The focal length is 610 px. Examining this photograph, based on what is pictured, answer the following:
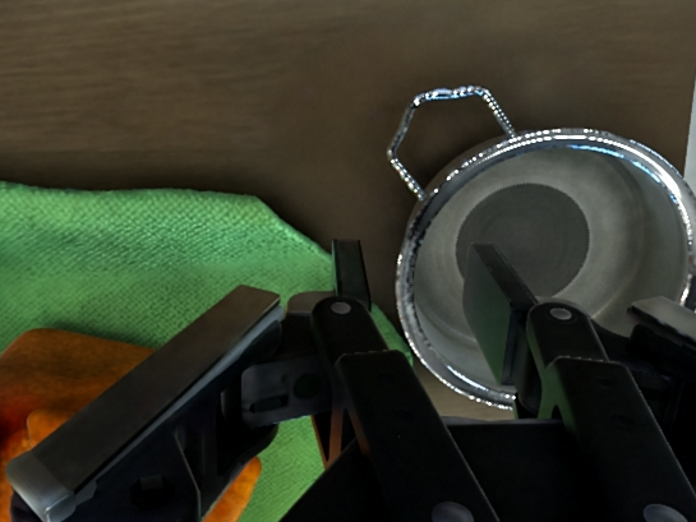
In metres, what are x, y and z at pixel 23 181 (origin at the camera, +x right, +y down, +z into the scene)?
(-0.115, -0.028, 0.206)

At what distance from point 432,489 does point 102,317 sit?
0.183m

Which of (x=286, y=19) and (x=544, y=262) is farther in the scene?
(x=544, y=262)

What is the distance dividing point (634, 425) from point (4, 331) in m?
0.220

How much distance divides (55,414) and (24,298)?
0.067 meters

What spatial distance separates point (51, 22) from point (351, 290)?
5.37 inches

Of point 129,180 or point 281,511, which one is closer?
point 129,180

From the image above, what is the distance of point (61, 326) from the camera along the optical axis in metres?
0.229

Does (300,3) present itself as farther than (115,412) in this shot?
Yes

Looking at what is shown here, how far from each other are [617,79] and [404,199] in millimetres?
81

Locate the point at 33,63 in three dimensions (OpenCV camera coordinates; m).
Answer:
(-0.105, -0.066, 0.190)

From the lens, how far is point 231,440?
4.78 inches

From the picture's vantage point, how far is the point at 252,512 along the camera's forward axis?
26.9cm

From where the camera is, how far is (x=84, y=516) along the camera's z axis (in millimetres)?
75

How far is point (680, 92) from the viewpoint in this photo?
206mm

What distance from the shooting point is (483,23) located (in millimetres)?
193

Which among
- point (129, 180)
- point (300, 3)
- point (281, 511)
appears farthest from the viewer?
point (281, 511)

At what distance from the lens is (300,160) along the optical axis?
20.8 cm

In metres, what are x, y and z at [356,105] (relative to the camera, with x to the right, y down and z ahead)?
(0.003, -0.053, 0.202)

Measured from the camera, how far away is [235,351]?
4.23 inches

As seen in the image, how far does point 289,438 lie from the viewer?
255mm

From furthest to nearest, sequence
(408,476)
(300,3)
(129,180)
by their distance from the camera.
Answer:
(129,180) > (300,3) > (408,476)
